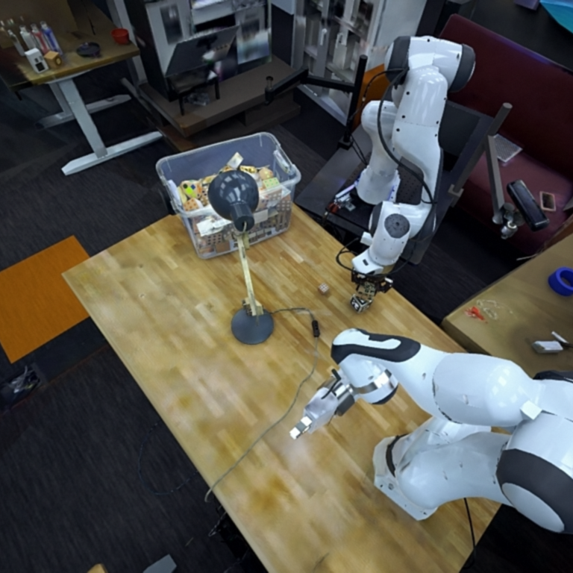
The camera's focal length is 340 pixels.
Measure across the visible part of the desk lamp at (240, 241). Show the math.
Actual size ≈ 57.2 cm
Opposite edges: (228, 170), (259, 343)
Size in pixels = sqrt((259 - 228)^2 + (343 - 170)^2) = 176 px
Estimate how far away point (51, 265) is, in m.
2.117
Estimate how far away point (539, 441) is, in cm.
42.5
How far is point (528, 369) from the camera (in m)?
1.149
